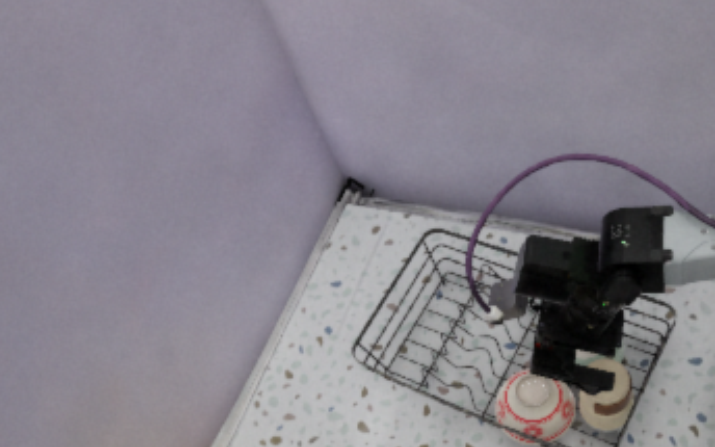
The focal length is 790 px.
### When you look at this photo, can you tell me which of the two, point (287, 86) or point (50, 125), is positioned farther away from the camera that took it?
Seen from the camera, of point (287, 86) and point (50, 125) the further one is point (287, 86).

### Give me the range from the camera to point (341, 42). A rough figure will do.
The camera sees point (341, 42) at a depth of 120 cm.

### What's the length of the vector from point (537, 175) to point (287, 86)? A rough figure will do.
Measured point to point, point (537, 175) and point (287, 86) are 42 cm apart.

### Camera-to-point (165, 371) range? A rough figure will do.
Point (165, 371) is at a depth of 113 cm.

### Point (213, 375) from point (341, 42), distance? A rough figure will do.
The actual distance between point (213, 375) and point (341, 42) is close to 53 cm.

